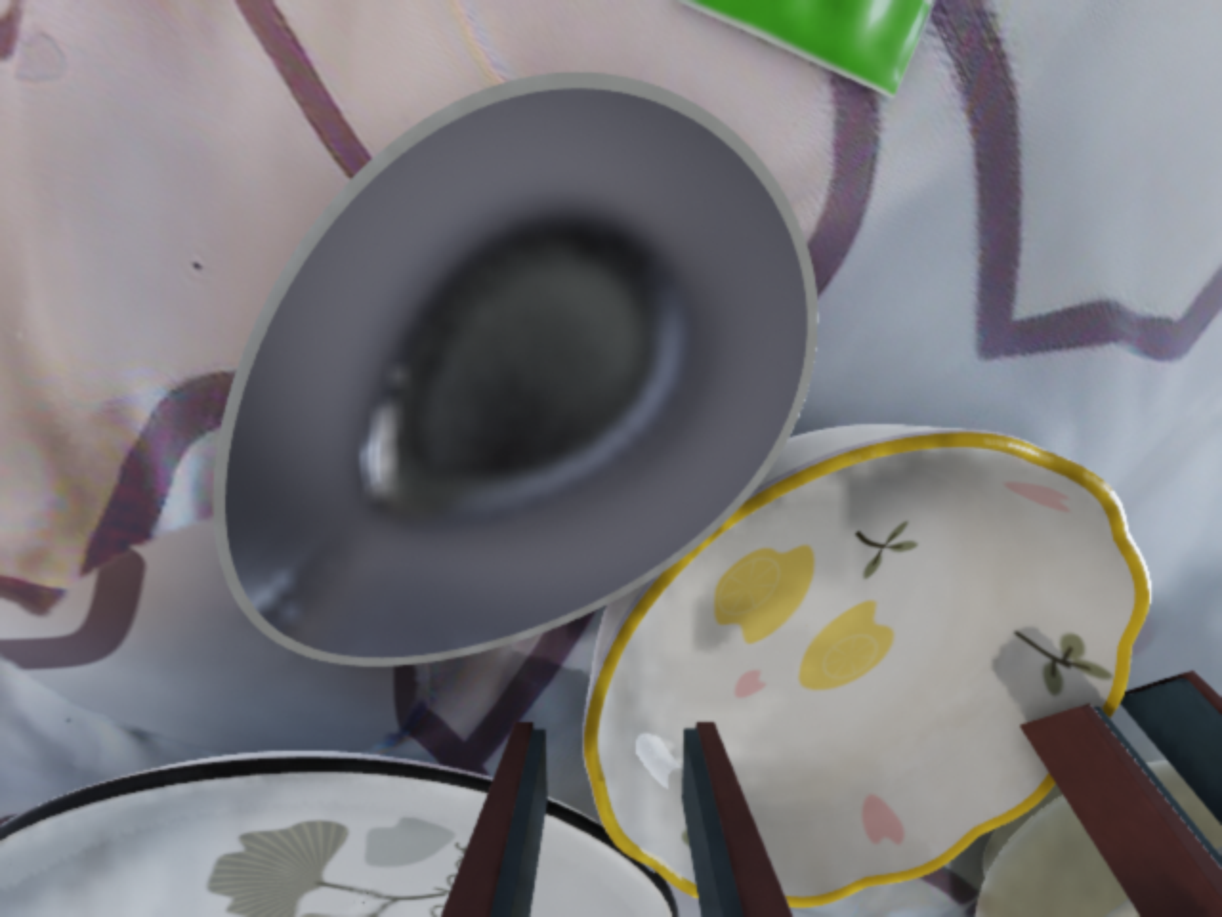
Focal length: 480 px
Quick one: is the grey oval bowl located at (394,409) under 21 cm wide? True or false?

True

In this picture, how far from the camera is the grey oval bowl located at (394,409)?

120 mm

